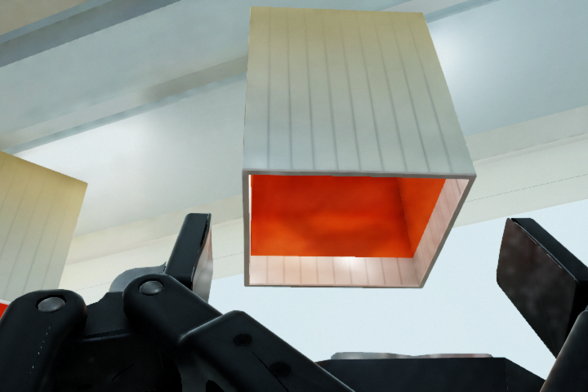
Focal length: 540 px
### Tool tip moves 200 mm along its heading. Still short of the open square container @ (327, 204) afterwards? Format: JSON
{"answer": false}

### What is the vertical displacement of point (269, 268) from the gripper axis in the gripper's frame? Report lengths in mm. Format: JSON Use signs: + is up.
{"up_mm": -37}

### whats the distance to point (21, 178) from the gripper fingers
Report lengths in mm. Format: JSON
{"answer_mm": 194}

